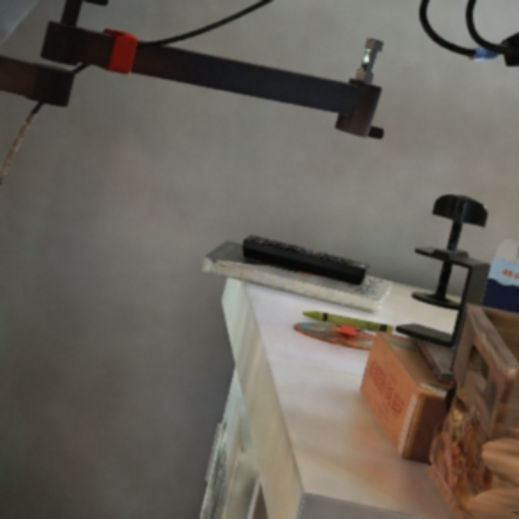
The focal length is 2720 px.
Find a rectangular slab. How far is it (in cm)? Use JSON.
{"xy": [307, 283], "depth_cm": 270.8}
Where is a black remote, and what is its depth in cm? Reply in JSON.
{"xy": [254, 250], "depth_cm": 276.5}
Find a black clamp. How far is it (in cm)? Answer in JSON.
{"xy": [453, 208], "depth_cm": 219.4}
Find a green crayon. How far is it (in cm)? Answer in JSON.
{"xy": [325, 316], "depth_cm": 257.7}
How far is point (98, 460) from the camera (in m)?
2.977
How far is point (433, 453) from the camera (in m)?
1.954
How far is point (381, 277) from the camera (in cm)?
298.6
